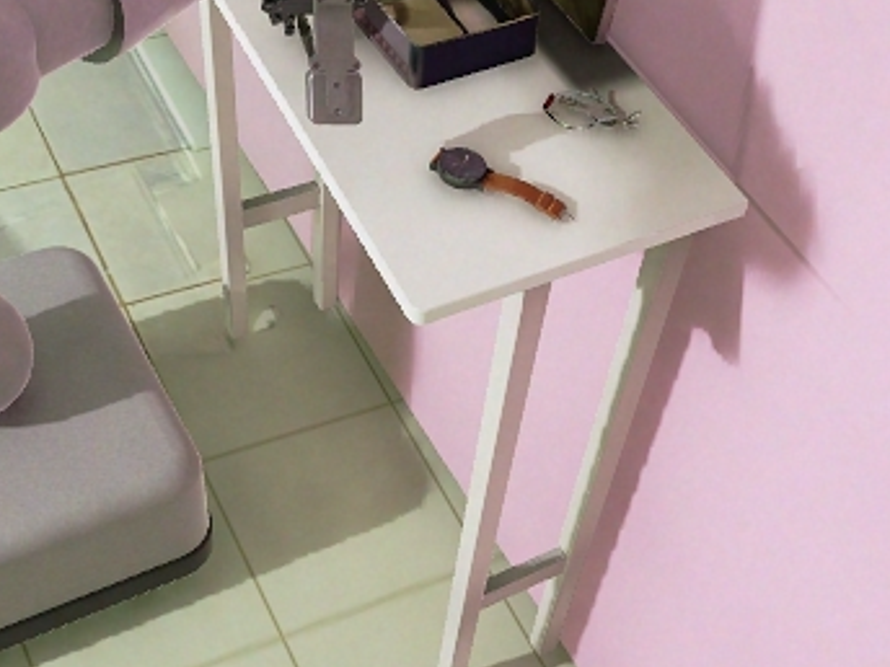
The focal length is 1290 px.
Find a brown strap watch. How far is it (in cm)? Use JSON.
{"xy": [464, 158], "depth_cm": 110.3}
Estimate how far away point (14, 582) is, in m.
1.63
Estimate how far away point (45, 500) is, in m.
1.61
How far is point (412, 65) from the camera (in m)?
1.15
